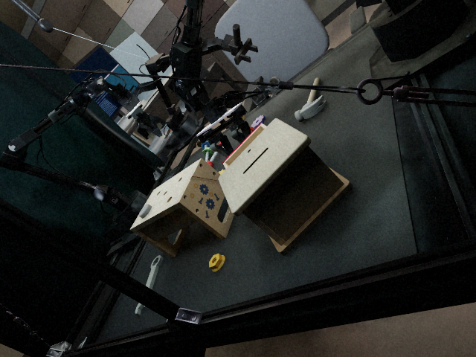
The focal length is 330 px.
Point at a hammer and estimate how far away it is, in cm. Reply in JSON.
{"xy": [312, 105], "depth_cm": 72.4}
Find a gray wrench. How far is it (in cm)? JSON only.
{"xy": [159, 261], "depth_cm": 84.0}
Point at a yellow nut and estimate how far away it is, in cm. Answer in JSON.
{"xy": [214, 262], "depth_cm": 63.6}
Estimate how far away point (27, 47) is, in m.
1.299
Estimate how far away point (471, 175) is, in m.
0.365
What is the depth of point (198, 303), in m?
0.597
